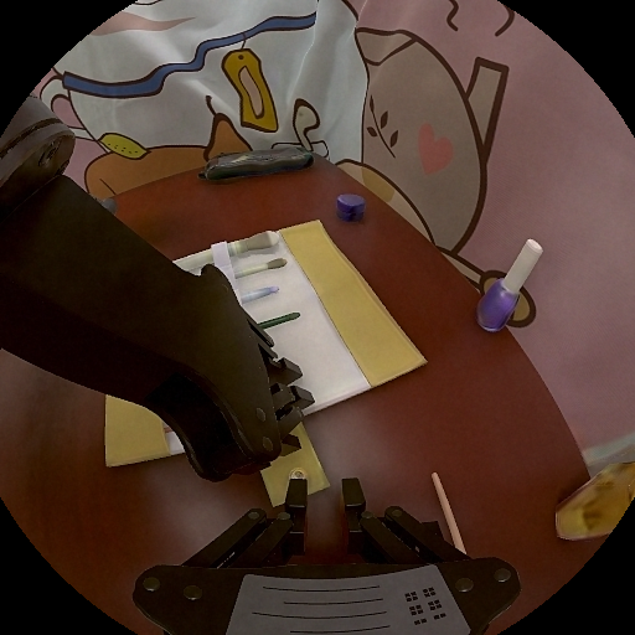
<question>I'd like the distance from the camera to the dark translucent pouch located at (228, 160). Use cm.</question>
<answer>39.5 centimeters</answer>
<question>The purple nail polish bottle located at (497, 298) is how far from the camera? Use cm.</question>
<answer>16.0 centimeters</answer>
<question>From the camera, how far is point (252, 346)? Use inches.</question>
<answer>3.8 inches</answer>
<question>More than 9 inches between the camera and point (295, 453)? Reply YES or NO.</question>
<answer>NO</answer>
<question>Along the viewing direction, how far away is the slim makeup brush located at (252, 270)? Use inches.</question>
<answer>8.2 inches</answer>
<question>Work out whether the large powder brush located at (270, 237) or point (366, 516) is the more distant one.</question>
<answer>The large powder brush located at (270, 237)</answer>
